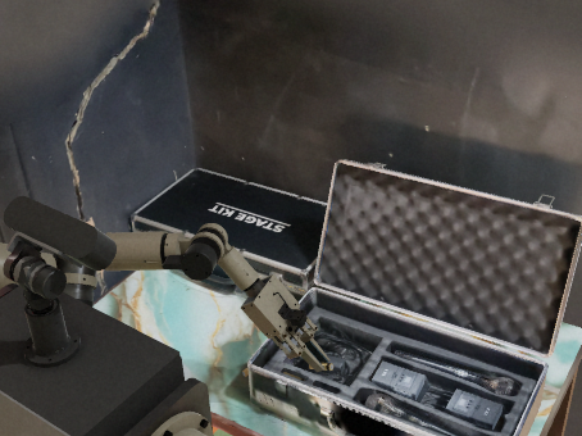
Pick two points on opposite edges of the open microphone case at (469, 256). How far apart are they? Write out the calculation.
Actual span ≈ 50.5 cm
Edges: (324, 219), (571, 283)
Span in the image = √((571 − 324)² + (283 − 219)²) = 255 px
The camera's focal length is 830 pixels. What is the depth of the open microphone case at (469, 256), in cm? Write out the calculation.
Distance = focal length × actual span / span in the image = 830 × 50.5 / 255 = 164.4 cm
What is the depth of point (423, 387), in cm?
165.3
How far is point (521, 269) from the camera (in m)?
1.578
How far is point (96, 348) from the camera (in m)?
1.059
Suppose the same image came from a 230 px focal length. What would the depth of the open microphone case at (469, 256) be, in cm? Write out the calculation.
Distance = focal length × actual span / span in the image = 230 × 50.5 / 255 = 45.5 cm
